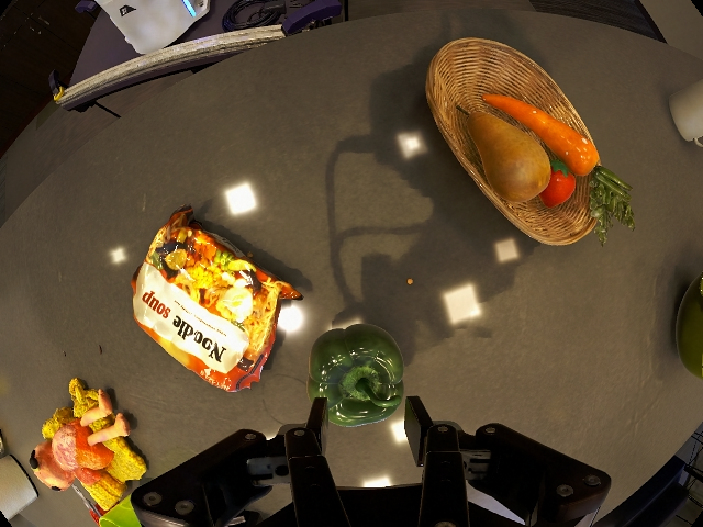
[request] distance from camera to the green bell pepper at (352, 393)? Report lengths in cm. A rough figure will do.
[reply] ~21 centimetres
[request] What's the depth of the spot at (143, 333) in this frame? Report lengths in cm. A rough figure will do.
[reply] ~28 centimetres
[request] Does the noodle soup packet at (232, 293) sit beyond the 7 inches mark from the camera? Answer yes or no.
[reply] yes
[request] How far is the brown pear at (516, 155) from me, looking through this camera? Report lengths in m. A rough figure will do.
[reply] ~0.21 metres
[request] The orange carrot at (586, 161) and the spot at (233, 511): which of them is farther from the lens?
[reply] the orange carrot at (586, 161)
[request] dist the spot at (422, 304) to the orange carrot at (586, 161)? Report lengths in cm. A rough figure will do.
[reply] ~22 centimetres
